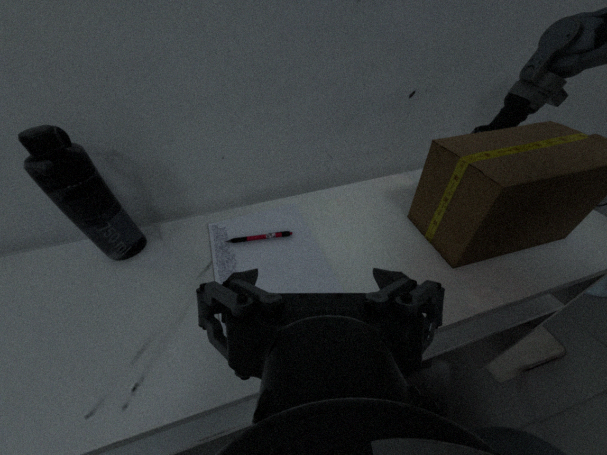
Range to the dark grey water bottle near (x=87, y=212)?
0.430 meters
What is the direct line distance between the dark grey water bottle near (x=87, y=212) and the brown cardboard box near (x=512, y=213)?
0.694 meters
How much distance separates the camera from the spot at pixel (x=533, y=157)?
0.388 meters
i need the depth for the brown cardboard box near (x=512, y=213)
0.389 meters
What distance separates the spot at pixel (x=297, y=212) from the camera?
0.596 meters
